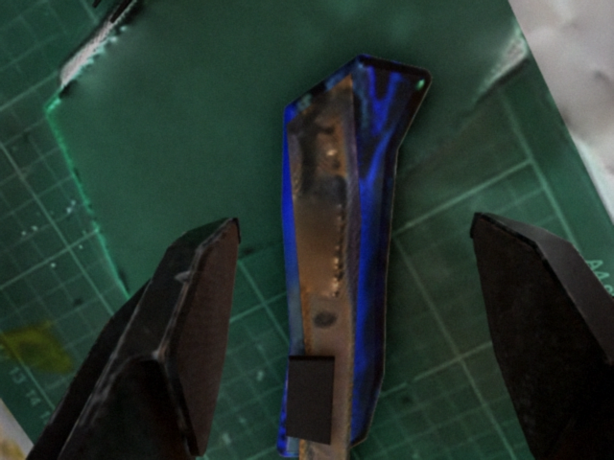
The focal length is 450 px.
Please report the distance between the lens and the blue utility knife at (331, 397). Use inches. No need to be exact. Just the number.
6
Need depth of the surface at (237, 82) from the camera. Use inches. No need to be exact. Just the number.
6
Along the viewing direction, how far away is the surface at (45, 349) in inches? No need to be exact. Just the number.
6
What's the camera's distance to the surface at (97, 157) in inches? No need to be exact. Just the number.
6
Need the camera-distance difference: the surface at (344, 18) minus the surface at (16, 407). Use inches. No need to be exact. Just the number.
-1
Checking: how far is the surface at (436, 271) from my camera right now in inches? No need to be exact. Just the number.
6
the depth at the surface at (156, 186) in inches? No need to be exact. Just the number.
6
